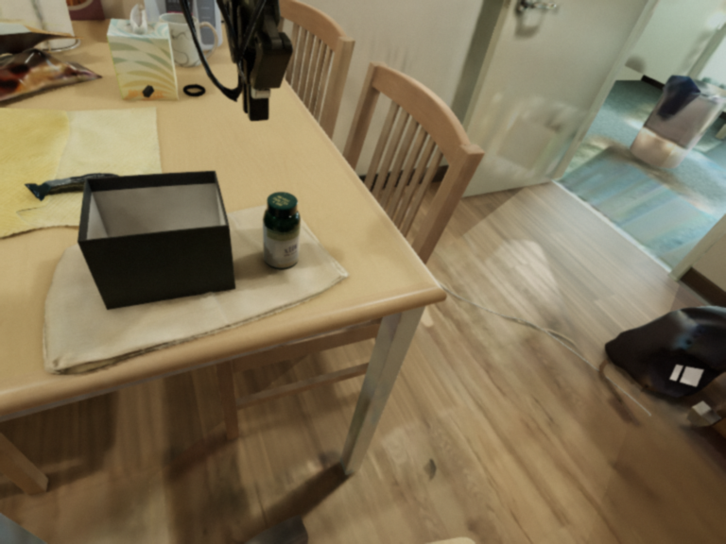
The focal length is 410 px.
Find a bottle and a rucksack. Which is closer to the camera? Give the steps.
Bottle: pixel (287, 229), depth ≈ 53.7 cm
Rucksack: pixel (683, 334), depth ≈ 140.9 cm
Comparison: 53.7 < 140.9
Closer: bottle
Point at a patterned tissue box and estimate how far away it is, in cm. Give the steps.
Location: (134, 59)
Endpoints: (112, 58), (171, 49)
Size in pixels = √((171 − 112)² + (58 − 49)²) = 60 px
Physical size ≈ 11.7 cm
Distance from the camera = focal length × physical size / size in pixels = 410 × 11.7 / 60 = 80.0 cm
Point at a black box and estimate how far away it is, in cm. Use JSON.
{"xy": [182, 247], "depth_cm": 47.1}
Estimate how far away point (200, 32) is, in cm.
113.6
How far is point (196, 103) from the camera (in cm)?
93.5
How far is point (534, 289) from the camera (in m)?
1.836
